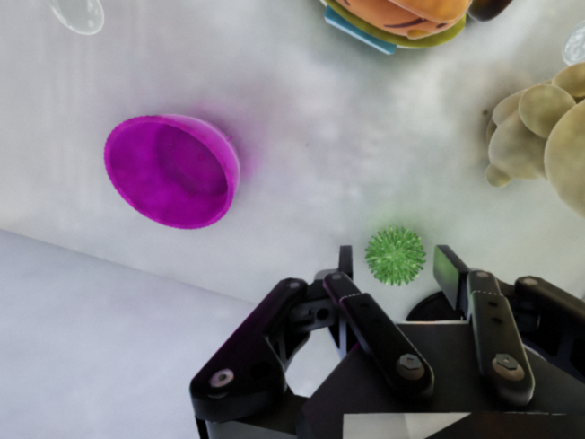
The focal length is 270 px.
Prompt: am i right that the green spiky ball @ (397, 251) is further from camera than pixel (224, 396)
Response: yes

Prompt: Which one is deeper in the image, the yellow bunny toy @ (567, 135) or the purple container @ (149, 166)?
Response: the purple container

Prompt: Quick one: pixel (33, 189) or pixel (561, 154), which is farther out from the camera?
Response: pixel (33, 189)

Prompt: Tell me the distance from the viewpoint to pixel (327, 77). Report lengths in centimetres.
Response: around 14 cm

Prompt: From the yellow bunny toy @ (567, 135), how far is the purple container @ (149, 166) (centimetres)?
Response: around 20 cm

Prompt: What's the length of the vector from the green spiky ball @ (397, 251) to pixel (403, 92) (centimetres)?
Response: around 9 cm

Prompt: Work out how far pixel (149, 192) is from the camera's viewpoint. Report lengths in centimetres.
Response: around 17 cm

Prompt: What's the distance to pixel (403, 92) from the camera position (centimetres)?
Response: around 13 cm

